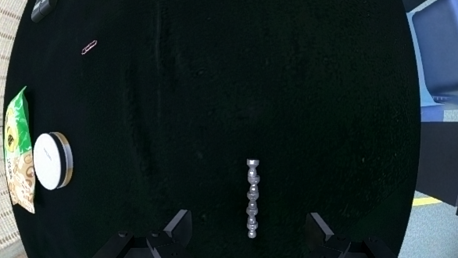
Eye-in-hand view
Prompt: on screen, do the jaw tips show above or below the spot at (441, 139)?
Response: Below.

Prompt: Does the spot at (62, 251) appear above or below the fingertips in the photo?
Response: Below.

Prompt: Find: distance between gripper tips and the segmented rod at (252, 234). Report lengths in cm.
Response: 5.2 cm.

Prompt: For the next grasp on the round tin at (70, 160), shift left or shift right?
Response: Left.

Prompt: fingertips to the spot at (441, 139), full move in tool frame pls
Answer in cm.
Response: Right: 34.3 cm, up: 7.0 cm, forward: 10.6 cm.

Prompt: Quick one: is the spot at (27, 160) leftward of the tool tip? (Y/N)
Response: Y.

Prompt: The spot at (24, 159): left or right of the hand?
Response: Left.

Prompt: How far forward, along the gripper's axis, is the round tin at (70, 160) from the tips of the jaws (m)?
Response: 0.044 m.

